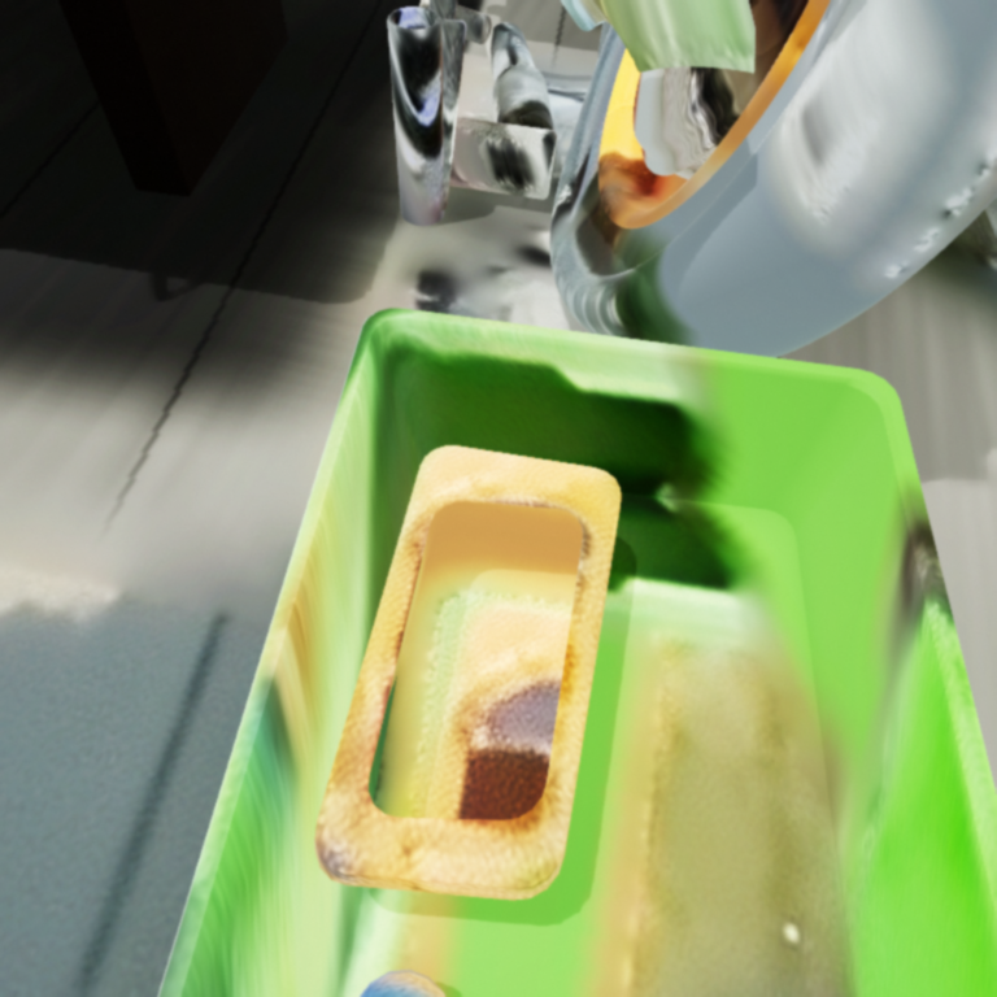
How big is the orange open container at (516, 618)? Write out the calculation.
Actual span ~ 19.0 cm
Opposite edges: (432, 893), (502, 453)
Span in the image = sqrt((502 - 432)**2 + (893 - 453)**2) = 446 px
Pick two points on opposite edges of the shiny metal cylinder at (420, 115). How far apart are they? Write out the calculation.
Actual span ~ 3.3 cm
Opposite edges: (394, 117), (442, 114)
Span in the image = sqrt((442 - 394)**2 + (117 - 114)**2) = 48 px
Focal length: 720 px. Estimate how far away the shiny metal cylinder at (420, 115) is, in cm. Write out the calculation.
Distance from the camera = focal length * actual span / span in the image = 720 * 3.3 / 48 = 49.5 cm
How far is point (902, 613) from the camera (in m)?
0.293
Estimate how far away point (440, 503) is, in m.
0.337
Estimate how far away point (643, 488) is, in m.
0.421
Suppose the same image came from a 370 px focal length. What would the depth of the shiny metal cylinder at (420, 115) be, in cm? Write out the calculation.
Distance from the camera = focal length * actual span / span in the image = 370 * 3.3 / 48 = 25.4 cm
